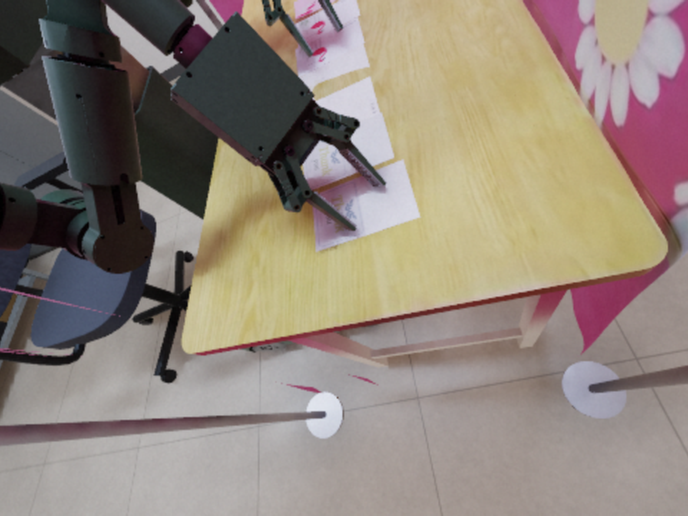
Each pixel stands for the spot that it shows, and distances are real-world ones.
distance from pixel 399,453 to pixel 260,182 is roughly 34.4 inches
Out of pixel 399,453 and pixel 308,383, the one further from the camera is pixel 308,383.
Of the two, pixel 192,66 and pixel 5,293, the farther is pixel 5,293.
Between pixel 261,403 and pixel 361,165, the one lying at greater depth is pixel 261,403.
The photo places pixel 260,182 at a depth of 20.5 inches.
From pixel 261,403 to pixel 192,66 it is 46.1 inches.
